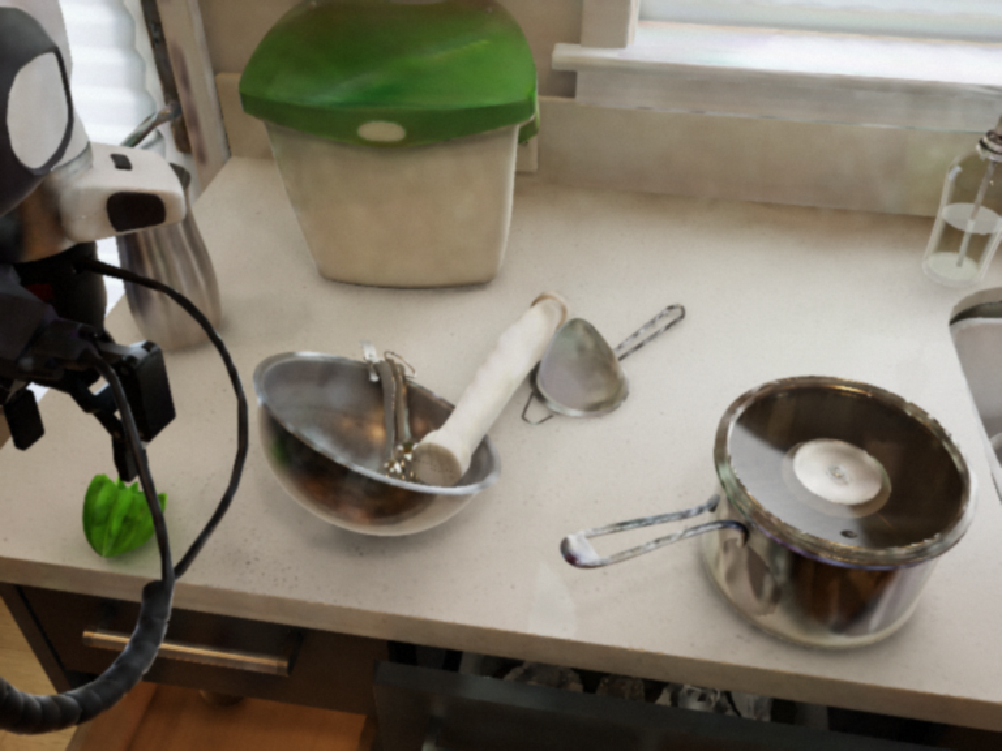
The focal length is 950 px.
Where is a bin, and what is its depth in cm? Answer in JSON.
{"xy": [422, 108], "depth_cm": 81.6}
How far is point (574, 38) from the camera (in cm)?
104.3
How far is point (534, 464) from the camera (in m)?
0.797
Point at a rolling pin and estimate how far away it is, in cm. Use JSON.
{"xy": [449, 443], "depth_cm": 69.0}
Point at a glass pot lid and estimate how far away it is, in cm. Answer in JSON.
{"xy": [878, 472], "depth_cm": 65.4}
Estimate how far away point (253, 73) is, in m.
0.861
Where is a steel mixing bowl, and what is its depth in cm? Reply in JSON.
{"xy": [325, 440], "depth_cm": 78.2}
